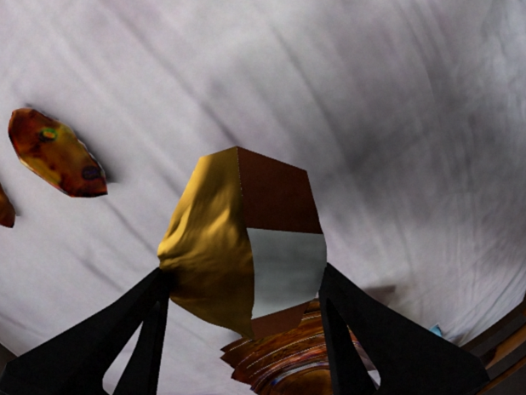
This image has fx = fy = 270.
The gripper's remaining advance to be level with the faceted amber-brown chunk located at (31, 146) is 4.6 centimeters.
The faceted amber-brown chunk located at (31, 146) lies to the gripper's left.
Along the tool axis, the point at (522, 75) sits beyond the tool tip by 7.0 centimeters.
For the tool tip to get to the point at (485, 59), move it 17.0 centimeters to the right, 10.7 centimeters up and 7.1 centimeters forward.
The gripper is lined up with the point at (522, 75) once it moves 22.4 centimeters to the right and 10.7 centimeters up.
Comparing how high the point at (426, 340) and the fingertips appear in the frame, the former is lower.
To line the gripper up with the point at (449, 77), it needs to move 13.4 centimeters to the right.
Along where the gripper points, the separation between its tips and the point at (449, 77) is 7.0 centimeters.
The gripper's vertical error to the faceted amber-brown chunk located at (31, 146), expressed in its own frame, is 4.3 centimeters up.
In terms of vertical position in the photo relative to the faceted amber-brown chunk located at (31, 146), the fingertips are further down.
